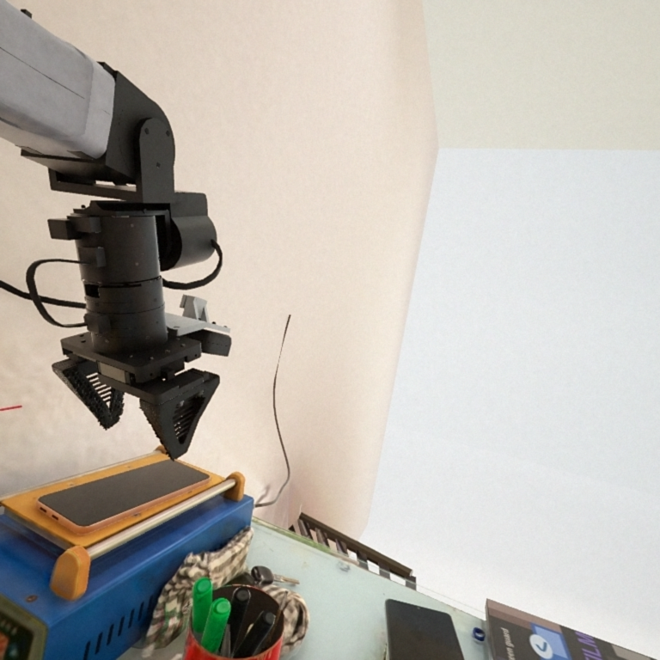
What's the distance to the green marker located at <216, 628> from the camera position (cm)? Tell me briefly.
=> 23.4 cm from the camera.
Q: distance between the green marker located at <216, 628> and the key located at <255, 577> (cm)? Tell me briefly.
=> Straight line: 24.1 cm.
what depth is the black marker located at <247, 651> at
(in cm) Answer in a sentence.
=> I'd say 23.9 cm.
Depth estimate for the smartphone located at <117, 500>, please. (in cm) Tell me briefly.
=> Estimated at 36.8 cm.
Which is closer to where the photo was taken from, pixel <64, 60> or pixel <218, 507>? Answer in a sentence.
=> Pixel <64, 60> sits closer.
Who's closer to the camera, the key located at <255, 577> or pixel <119, 372>? Answer in a sentence.
=> Pixel <119, 372> is closest.
I'm trying to figure out how much farther back pixel <127, 179> is than pixel <55, 111>. Any idea (cm)? Answer in a sentence.
=> It's 5.8 cm deeper.
Distance from the smartphone located at <117, 500> to the black marker located at <247, 651> (cm)? Tell me briefly.
=> Just about 20.6 cm.
